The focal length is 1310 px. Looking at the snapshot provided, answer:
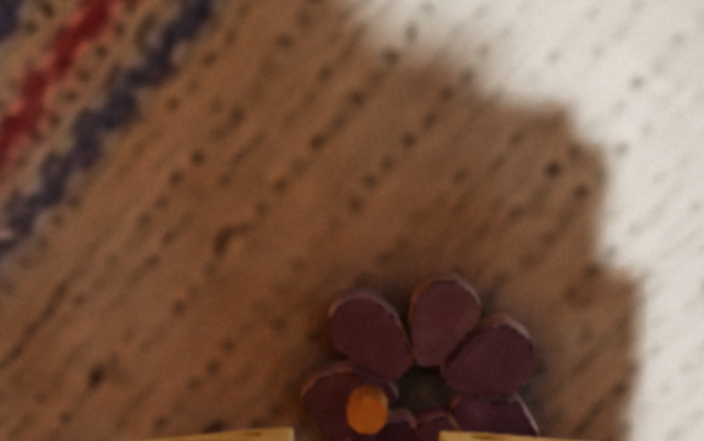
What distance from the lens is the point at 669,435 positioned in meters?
0.203

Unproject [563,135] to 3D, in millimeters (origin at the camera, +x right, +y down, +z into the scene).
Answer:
(31, -12, 190)

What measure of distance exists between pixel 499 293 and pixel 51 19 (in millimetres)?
77

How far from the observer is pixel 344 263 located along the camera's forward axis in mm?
196

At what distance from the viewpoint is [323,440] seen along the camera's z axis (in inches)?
8.03

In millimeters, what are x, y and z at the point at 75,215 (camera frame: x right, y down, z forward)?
(-41, -1, 194)

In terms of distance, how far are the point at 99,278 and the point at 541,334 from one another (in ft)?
0.221

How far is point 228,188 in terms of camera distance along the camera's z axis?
0.193 m

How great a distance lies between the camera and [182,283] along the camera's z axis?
197 mm

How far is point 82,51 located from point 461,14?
5.4 cm

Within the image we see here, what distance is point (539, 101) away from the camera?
18.9 centimetres

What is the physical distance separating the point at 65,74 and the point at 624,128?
8.1 centimetres

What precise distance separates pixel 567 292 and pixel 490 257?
0.013 m

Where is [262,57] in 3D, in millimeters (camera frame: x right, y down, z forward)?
(-13, -23, 187)

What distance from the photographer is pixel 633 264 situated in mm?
196

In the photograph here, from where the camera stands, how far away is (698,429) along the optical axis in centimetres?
20.2

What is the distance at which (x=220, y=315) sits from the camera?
198 millimetres

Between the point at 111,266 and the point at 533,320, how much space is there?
0.064 meters
